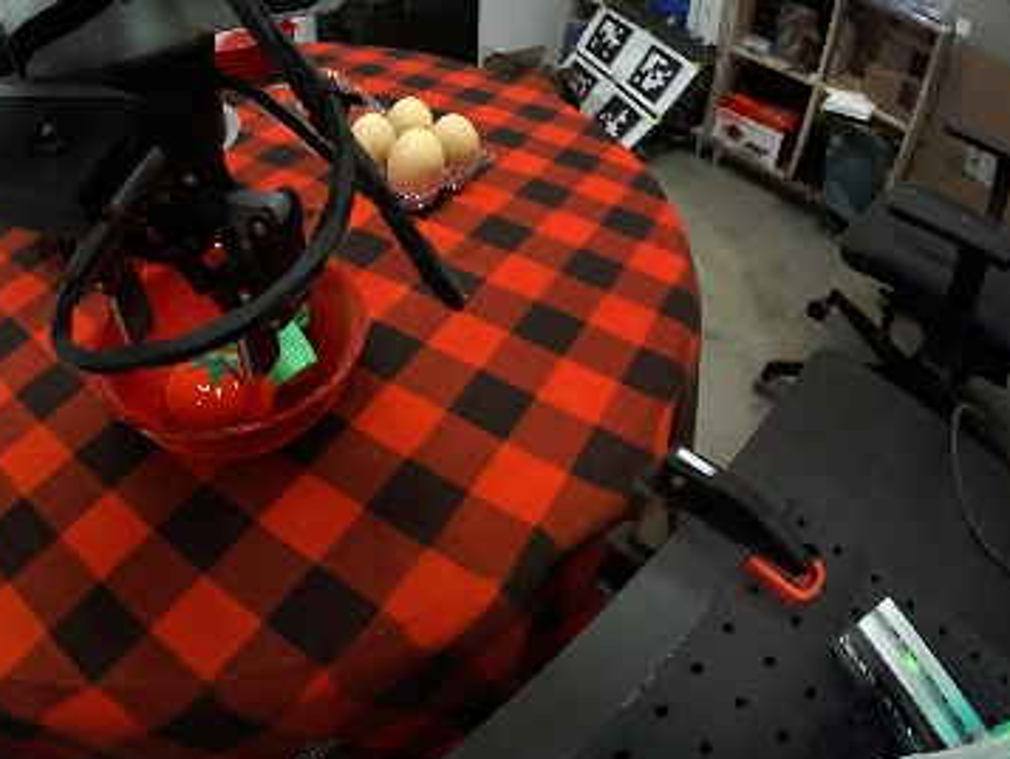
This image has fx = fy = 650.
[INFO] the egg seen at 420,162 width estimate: 1.8 inches
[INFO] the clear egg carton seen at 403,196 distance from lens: 20.6 inches
